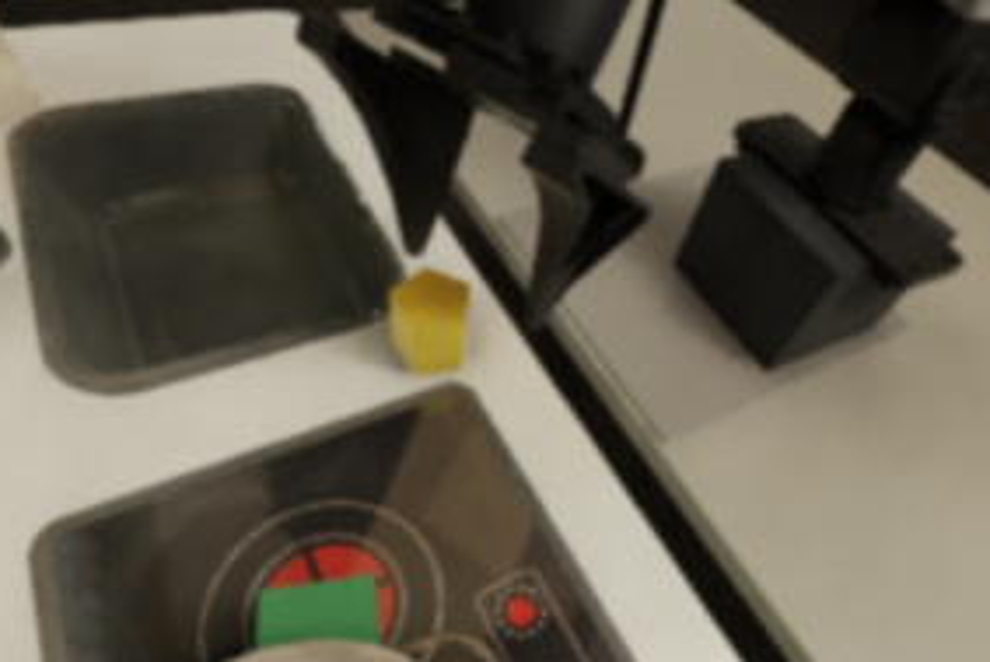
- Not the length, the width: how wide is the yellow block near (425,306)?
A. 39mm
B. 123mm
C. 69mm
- A.
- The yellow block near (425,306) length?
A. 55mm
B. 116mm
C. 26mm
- A.
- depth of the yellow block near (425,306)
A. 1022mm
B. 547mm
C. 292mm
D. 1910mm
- C.
